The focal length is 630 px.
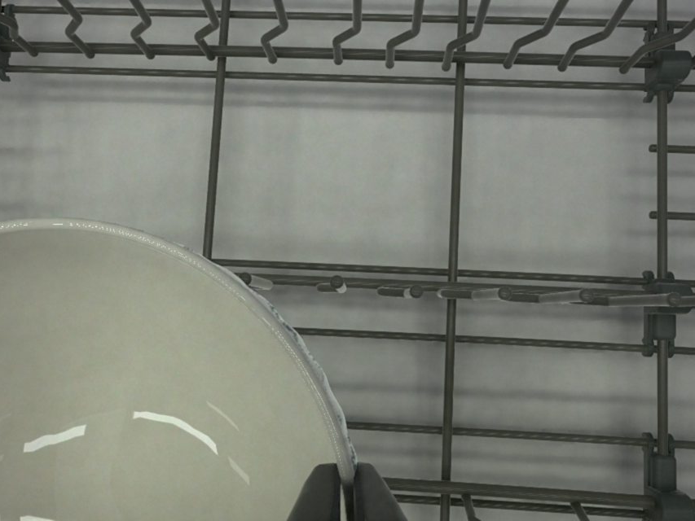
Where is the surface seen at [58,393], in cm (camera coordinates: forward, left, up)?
(16.5, 7.6, -3.5)

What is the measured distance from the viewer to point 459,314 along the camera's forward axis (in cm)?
30.9

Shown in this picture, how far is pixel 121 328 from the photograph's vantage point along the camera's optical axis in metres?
0.161

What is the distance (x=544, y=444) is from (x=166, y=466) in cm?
19.7

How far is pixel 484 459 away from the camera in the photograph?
0.984 feet

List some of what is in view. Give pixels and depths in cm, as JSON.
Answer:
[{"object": "grey dish rack", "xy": [658, 326], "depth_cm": 26.2}]

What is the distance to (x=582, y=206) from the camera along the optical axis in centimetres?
31.2

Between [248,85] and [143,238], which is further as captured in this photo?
[248,85]

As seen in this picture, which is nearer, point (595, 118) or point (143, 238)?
point (143, 238)

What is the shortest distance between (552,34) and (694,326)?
0.162 m

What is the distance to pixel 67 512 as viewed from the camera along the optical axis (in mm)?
165

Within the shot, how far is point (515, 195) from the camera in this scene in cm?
31.4

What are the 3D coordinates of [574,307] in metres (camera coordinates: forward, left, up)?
(0.307, -0.110, -0.023)

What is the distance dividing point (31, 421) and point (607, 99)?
0.291m

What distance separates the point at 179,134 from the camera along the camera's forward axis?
0.326m

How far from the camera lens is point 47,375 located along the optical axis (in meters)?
0.163

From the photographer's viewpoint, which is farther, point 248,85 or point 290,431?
point 248,85

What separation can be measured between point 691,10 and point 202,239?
275mm
